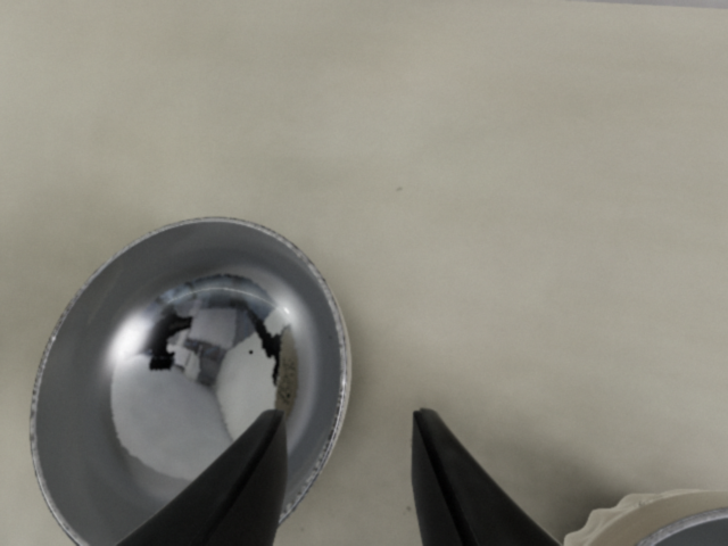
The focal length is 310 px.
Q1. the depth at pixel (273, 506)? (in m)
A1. It's about 0.075 m away.

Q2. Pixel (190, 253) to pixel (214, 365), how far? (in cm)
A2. Around 6.7 cm, point to point.

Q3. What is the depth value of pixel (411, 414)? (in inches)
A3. Roughly 6.7 in from the viewpoint.

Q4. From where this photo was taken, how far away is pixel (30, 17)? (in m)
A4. Around 0.339 m.

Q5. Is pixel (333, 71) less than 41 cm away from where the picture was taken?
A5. Yes.

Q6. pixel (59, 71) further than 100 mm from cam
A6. Yes.

